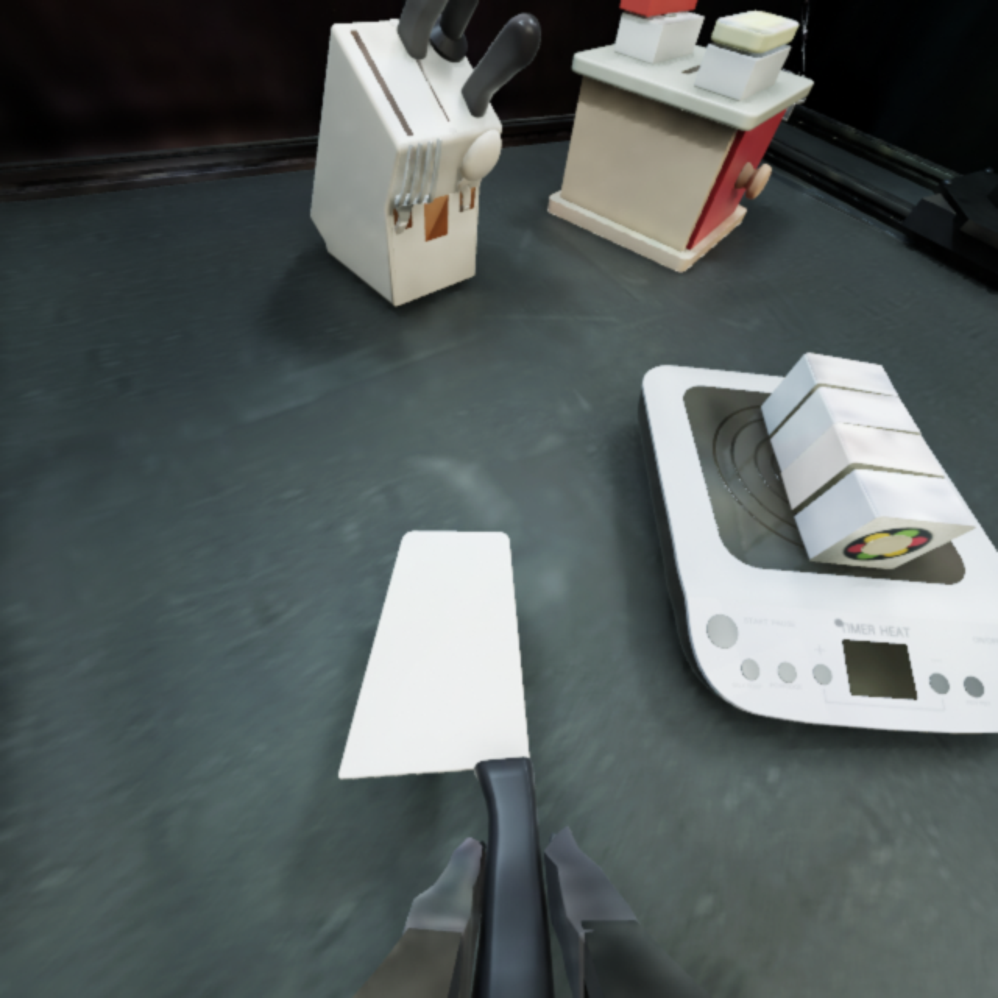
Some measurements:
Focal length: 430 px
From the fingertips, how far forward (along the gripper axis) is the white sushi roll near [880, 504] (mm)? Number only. 64
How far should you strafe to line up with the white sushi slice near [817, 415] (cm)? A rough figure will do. 14 to the right
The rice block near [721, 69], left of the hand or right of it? right
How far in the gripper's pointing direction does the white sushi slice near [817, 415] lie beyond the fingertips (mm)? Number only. 104
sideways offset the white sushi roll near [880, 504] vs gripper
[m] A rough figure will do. 0.14 to the right
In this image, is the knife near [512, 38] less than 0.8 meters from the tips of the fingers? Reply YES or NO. YES.
